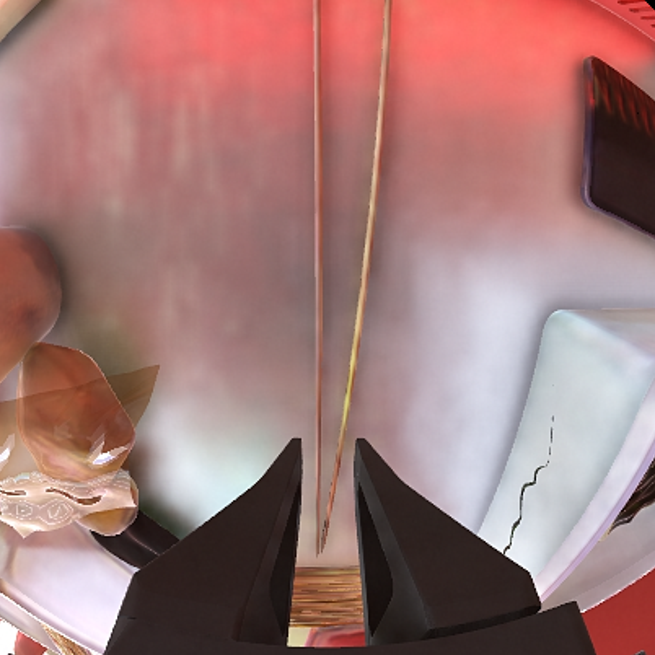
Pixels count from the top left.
- Estimate the camera's range to the wooden skewer at 318,108. Measure in cm. Use a full sentence.
- The camera sees the wooden skewer at 318,108 at a depth of 10.3 centimetres.
- Depth reading at the black rectangular slab at 639,175? Measure in cm. Use a full sentence.
- The black rectangular slab at 639,175 lies at roughly 10.8 centimetres from the camera.
- Distance from camera to the small plastic bag at 75,470: does it exceed 4.5 centimetres?
- Yes
- Is pixel 25,559 at less than 27 centimetres from the camera?
- Yes
- Give me the depth of pixel 144,20. Measure in cm. Use a full sentence.
- The distance between the lens and pixel 144,20 is 8.2 centimetres.
- Work out how far pixel 566,445 is from the camera's viewpoint. Measure in cm. Use a full sentence.
- Pixel 566,445 lies at roughly 11.3 centimetres from the camera.
- From the camera, how far is pixel 426,30? Measure in cm. Use a full sentence.
- The distance from the camera to pixel 426,30 is 9.4 centimetres.
- what is distance of pixel 377,383 to the camera
Measure in cm. Use a full sentence.
- In camera coordinates, pixel 377,383 has a depth of 15.0 centimetres.
